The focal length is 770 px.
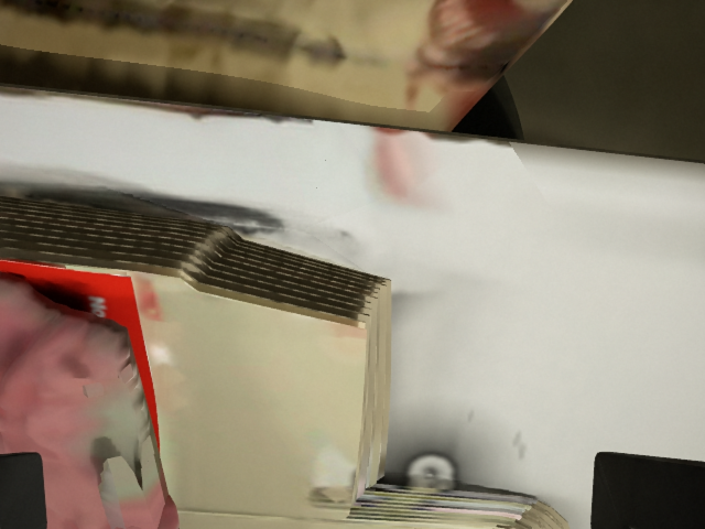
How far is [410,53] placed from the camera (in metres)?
0.27

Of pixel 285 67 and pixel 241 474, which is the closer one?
pixel 241 474

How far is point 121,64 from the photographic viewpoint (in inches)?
11.51

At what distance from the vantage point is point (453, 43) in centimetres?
27.4

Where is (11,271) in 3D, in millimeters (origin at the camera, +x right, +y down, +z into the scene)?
(-83, 2, 188)

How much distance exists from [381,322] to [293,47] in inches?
4.33

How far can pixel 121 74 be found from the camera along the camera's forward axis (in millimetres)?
293

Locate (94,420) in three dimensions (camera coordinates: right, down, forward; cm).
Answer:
(-6.3, 3.8, 18.7)

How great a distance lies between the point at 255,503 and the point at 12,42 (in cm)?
19.9

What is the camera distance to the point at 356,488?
9.73 inches

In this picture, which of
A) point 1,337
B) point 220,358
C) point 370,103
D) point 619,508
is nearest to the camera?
point 619,508

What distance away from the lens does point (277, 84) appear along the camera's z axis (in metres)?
0.28

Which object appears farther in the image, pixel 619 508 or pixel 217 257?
pixel 217 257

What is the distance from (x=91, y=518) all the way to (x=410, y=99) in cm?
16.7

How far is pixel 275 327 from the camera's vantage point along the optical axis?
0.20 m

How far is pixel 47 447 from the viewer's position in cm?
19.0

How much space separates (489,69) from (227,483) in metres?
0.17

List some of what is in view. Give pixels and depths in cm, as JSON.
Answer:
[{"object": "cardboard sheet", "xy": [386, 418], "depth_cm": 25.2}]
